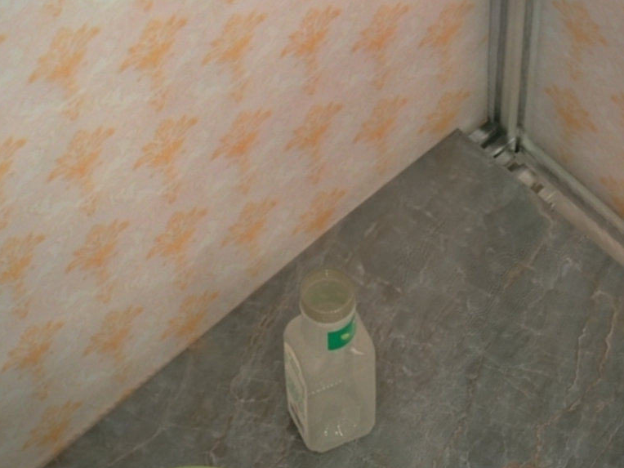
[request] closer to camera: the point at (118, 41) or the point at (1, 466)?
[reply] The closer one is the point at (118, 41).
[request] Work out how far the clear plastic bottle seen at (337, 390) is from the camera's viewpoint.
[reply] 2.05 m.
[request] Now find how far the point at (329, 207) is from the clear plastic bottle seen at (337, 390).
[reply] I'd say 0.22 m.
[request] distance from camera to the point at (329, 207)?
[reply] The depth is 2.22 m.
